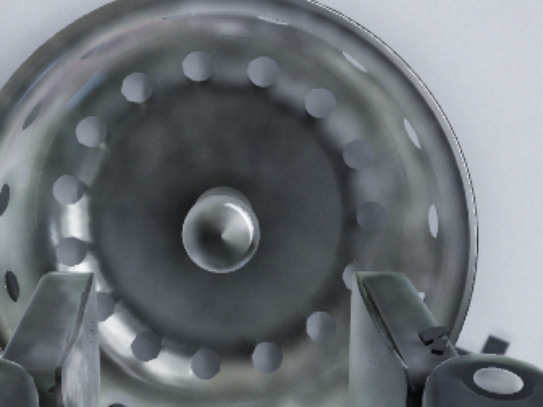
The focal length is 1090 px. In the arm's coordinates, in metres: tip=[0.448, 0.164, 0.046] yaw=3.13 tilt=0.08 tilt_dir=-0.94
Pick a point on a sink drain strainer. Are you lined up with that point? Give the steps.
Sink drain strainer: pixel (173, 207)
Where the gripper would land: (230, 247)
Error right in the image ≈ -0.010 m
Error up in the image ≈ 0.007 m
Image right, in the arm's axes = (cos(yaw), sin(yaw)) = (cos(3.13), sin(3.13)) = (-1.000, 0.012)
Image up, in the arm's axes = (-sin(yaw), cos(yaw)) = (-0.012, -1.000)
Move = error right × image right + error up × image up = -0.010 × (-1.000, 0.012) + 0.007 × (-0.012, -1.000) = (0.010, -0.007) m
New position = tip + move = (0.448, 0.164) + (0.010, -0.007) = (0.458, 0.157) m
Distance to move = √(0.010² + (-0.007)²) = 0.012 m
Lined up (within 0.02 m)? 0.012 < 0.02, so yes
